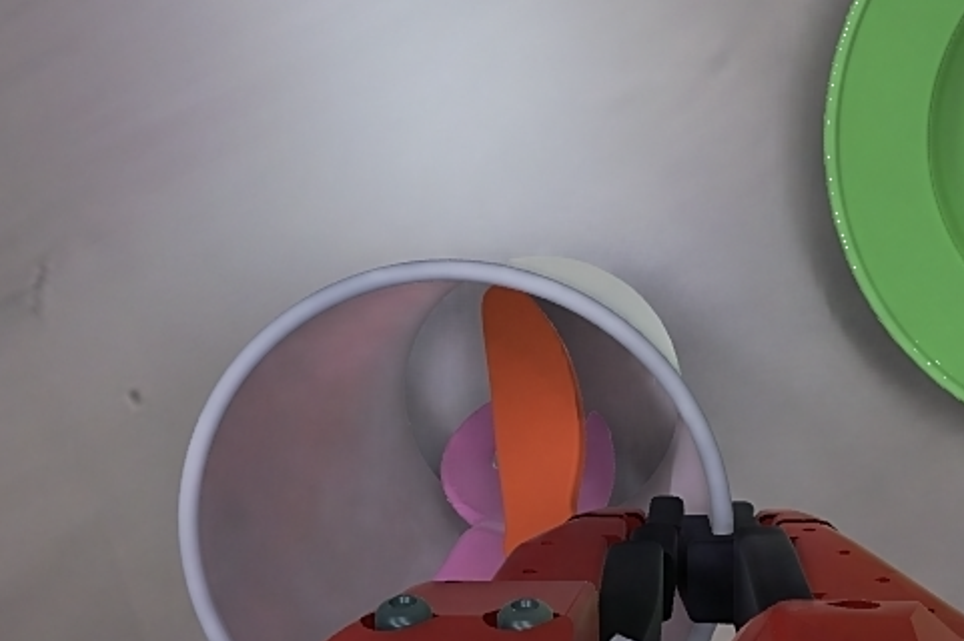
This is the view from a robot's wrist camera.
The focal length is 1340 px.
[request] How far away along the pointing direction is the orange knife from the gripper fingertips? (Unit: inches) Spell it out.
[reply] one inch
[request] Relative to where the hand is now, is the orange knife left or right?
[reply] left
